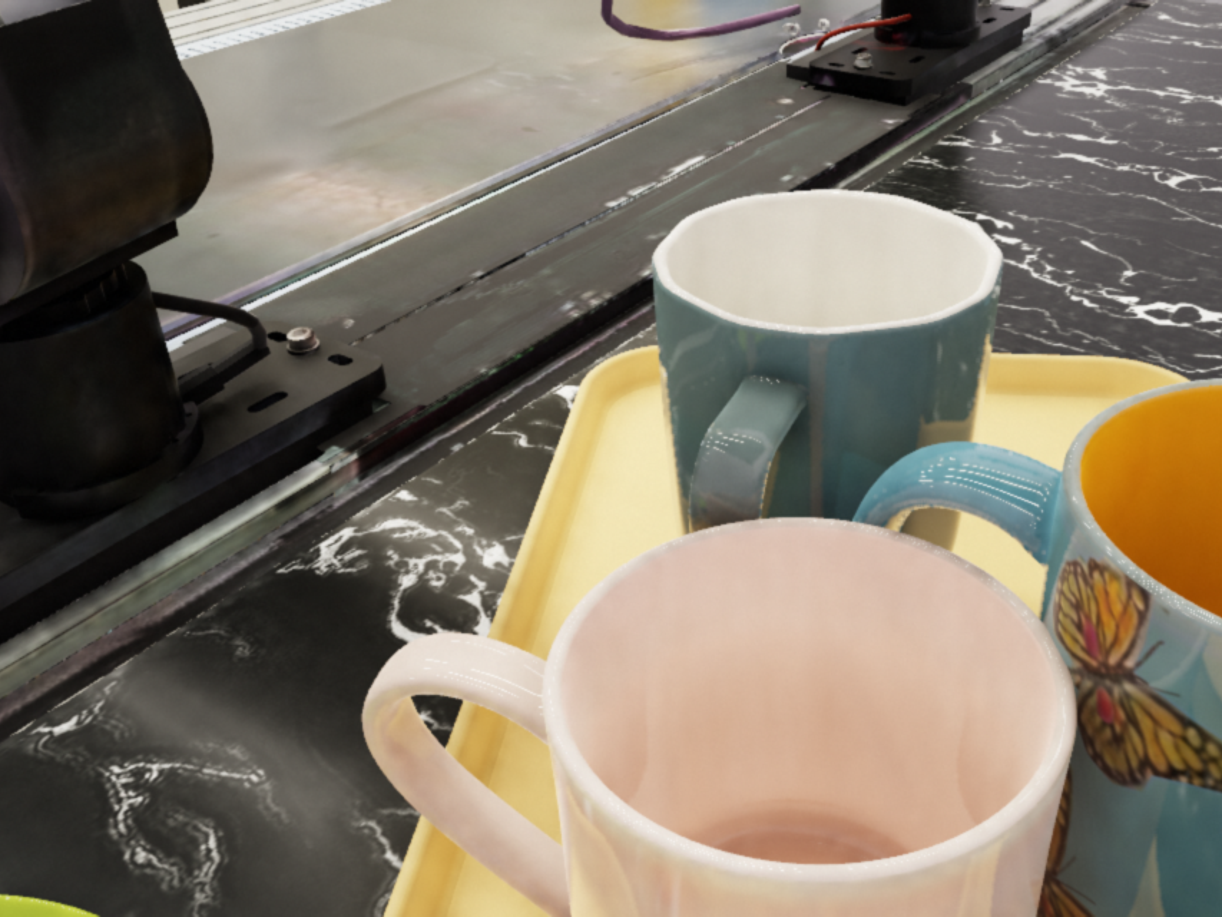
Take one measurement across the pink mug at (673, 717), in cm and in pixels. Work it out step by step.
True span ≈ 12.8 cm
Edges: (362, 717), (1077, 717)
Span in pixels = 1077 - 362 = 715 px
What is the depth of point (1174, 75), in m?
0.81
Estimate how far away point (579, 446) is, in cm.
42.8
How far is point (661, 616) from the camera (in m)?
0.25
